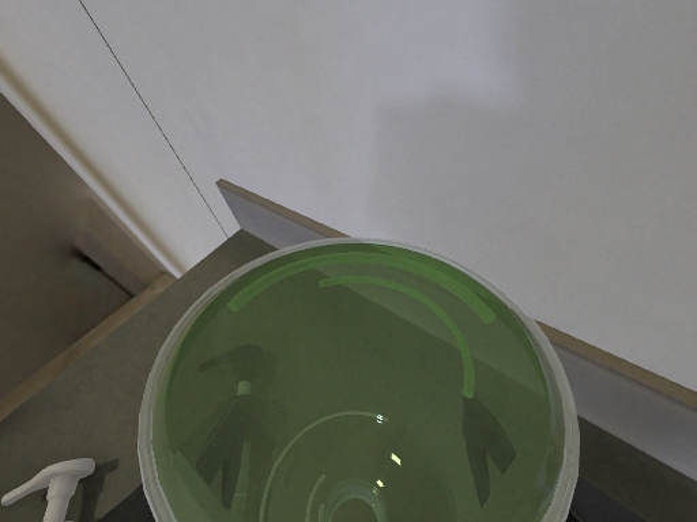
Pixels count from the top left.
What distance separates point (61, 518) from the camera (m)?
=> 0.159 m.
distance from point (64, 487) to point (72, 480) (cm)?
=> 0.4 cm.
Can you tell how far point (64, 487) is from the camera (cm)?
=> 16.5 cm.
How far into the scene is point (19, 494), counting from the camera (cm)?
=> 16.7 cm.
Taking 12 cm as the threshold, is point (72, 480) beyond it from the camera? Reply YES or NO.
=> YES.
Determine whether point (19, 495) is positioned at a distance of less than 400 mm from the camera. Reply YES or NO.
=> YES.
